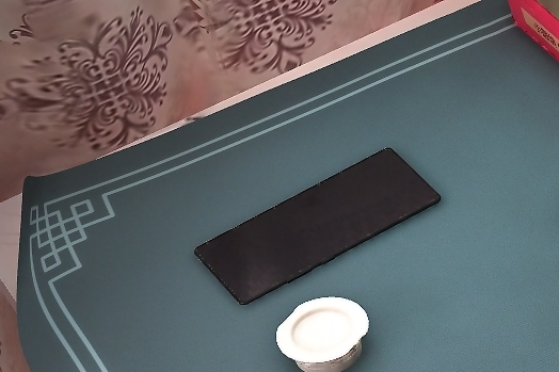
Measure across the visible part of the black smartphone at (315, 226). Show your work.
Physical size: about 17.8 cm
Opposite edges: (216, 278), (418, 173)
Size in the image = sqrt((418 - 216)^2 + (278 - 173)^2) = 228 px
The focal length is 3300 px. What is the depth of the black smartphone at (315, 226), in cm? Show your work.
Depth = focal length * physical size / size in the image = 3300 * 17.8 / 228 = 257.6 cm
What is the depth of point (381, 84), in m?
2.62
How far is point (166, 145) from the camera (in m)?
2.62
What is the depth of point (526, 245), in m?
2.46
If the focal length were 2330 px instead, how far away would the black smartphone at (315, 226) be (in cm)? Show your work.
Depth = focal length * physical size / size in the image = 2330 * 17.8 / 228 = 181.9 cm
